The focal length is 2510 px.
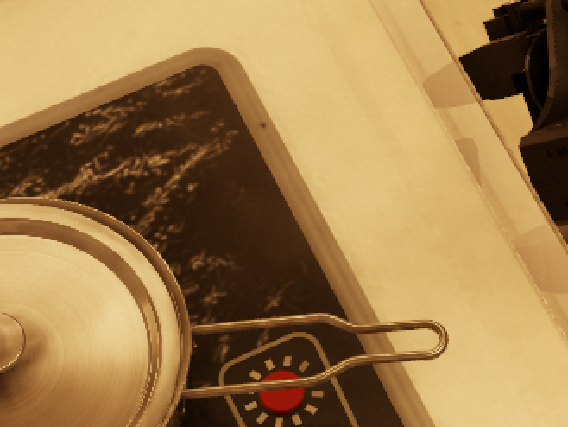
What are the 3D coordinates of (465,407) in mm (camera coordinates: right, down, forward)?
(50, 53, 689)

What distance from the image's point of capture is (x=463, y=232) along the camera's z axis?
0.718 meters

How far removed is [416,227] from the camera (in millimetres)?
721

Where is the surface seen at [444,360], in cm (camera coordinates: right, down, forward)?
(4.5, 4.1, 69.7)

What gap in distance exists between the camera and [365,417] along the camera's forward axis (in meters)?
0.686

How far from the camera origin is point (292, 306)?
27.79 inches

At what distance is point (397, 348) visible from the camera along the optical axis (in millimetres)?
701

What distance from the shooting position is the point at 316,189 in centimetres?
73.1

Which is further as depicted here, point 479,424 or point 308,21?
point 308,21

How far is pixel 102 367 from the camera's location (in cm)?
66.7

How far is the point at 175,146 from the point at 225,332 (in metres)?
0.065

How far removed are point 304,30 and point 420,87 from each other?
0.136 feet

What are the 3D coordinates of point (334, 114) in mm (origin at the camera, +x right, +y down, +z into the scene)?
(15, -29, 744)

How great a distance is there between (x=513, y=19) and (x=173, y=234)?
12.6 centimetres

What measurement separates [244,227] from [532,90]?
98mm

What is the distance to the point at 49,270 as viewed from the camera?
685 mm

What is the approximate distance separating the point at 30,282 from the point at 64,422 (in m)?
0.045

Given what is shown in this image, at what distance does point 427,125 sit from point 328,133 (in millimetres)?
29

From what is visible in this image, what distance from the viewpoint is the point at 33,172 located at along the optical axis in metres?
0.738
